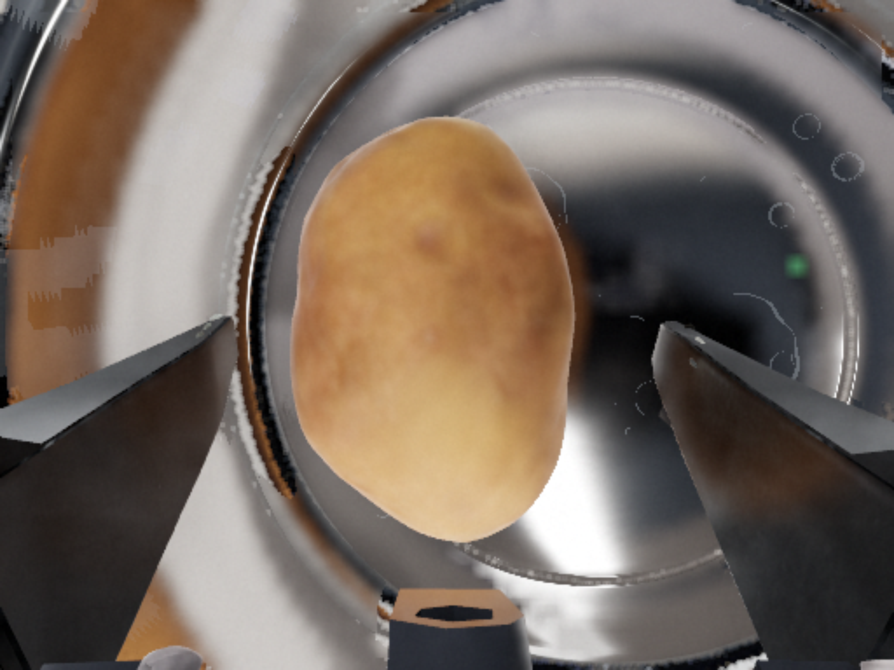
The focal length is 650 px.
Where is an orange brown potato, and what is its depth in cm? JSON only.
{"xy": [432, 271], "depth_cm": 11.9}
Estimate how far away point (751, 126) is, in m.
0.153
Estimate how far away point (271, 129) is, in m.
0.171
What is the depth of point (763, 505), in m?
0.098
